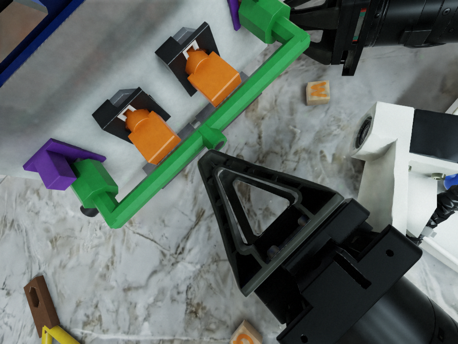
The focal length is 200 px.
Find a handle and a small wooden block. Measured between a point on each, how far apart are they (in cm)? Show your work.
Handle: at (45, 312), depth ~ 30.7 cm
Small wooden block: at (322, 95), depth ~ 27.2 cm
Gap across the image ~ 53.2 cm
Depth gap = 30.7 - 27.2 = 3.5 cm
Total distance = sqrt(gap across the image**2 + depth gap**2) = sqrt(53.2**2 + 3.5**2) = 53.3 cm
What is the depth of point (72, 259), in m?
0.331
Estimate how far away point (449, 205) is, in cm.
11.3
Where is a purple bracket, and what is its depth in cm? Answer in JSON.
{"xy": [59, 168], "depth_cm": 13.7}
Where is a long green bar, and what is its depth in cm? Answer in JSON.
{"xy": [271, 24], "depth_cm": 14.9}
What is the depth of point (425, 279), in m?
0.220
